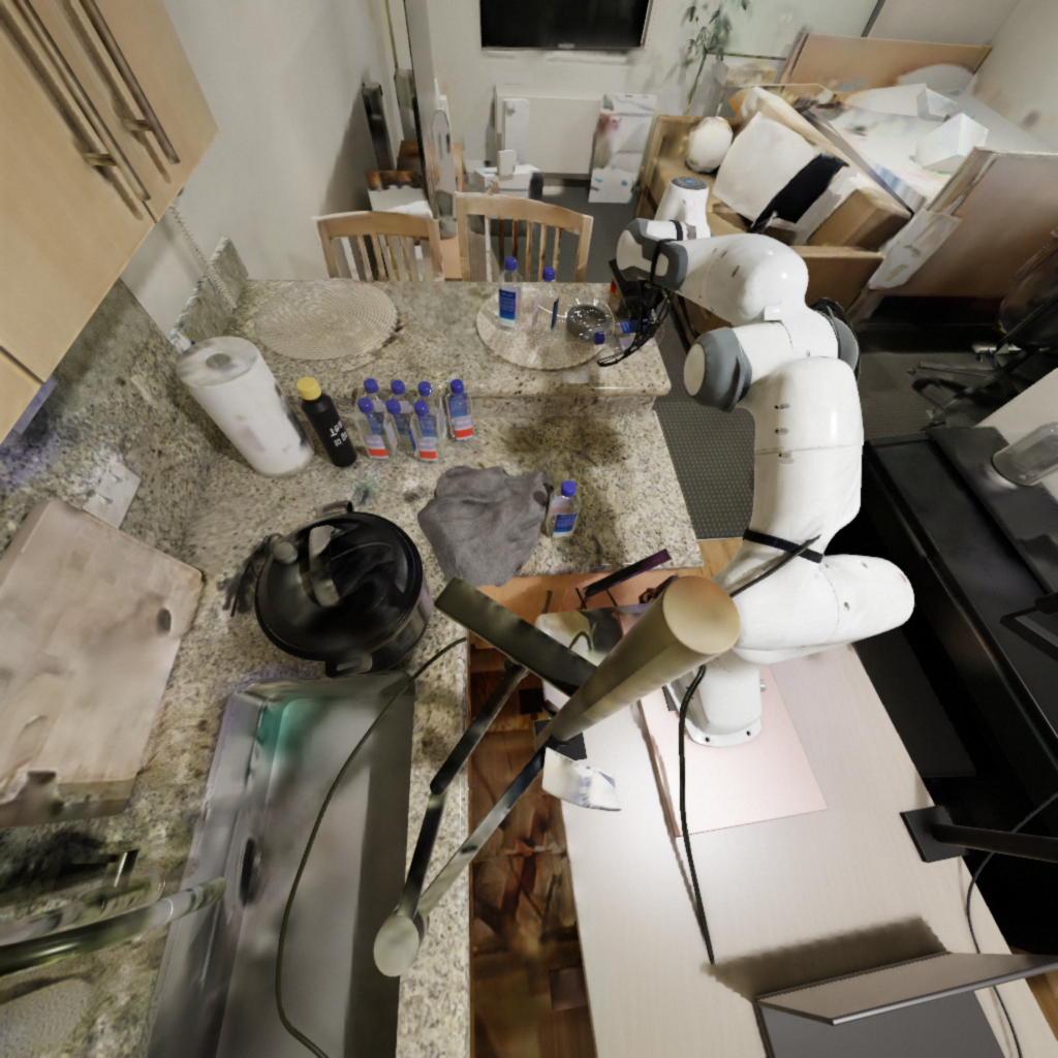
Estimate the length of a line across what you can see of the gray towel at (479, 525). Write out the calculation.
Real size ~ 28.8 cm
Opposite edges: (417, 516), (538, 534)
Apparent size = sqrt((538 - 417)**2 + (534 - 516)**2) = 122 px
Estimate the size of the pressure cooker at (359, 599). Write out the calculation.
Real size ~ 30.5 cm
Opposite edges: (272, 549), (423, 635)
Apparent size = sqrt((423 - 272)**2 + (635 - 549)**2) = 174 px
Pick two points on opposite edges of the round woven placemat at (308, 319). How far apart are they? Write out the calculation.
Real size ~ 36.9 cm
Opposite edges: (255, 319), (393, 319)
Apparent size = 393 - 255 = 138 px
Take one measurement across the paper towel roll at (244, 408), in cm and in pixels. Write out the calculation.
Real size ~ 15.2 cm
Opposite edges: (221, 428), (276, 382)
Apparent size = sqrt((276 - 221)**2 + (428 - 382)**2) = 72 px
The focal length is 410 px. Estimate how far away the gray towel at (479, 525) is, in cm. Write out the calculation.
Depth = focal length * real size / apparent size = 410 * 28.8 / 122 = 96.8 cm
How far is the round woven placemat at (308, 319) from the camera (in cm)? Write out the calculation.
Depth = focal length * real size / apparent size = 410 * 36.9 / 138 = 109.6 cm
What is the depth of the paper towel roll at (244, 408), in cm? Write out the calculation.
Depth = focal length * real size / apparent size = 410 * 15.2 / 72 = 86.6 cm
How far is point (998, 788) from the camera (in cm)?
133.4
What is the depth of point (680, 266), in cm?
64.6
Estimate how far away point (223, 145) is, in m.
1.167
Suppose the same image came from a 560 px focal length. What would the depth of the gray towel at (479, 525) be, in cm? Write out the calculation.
Depth = focal length * real size / apparent size = 560 * 28.8 / 122 = 132.2 cm
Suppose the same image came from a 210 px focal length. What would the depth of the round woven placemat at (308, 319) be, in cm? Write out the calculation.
Depth = focal length * real size / apparent size = 210 * 36.9 / 138 = 56.2 cm
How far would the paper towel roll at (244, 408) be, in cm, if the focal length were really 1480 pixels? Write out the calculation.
Depth = focal length * real size / apparent size = 1480 * 15.2 / 72 = 312.4 cm
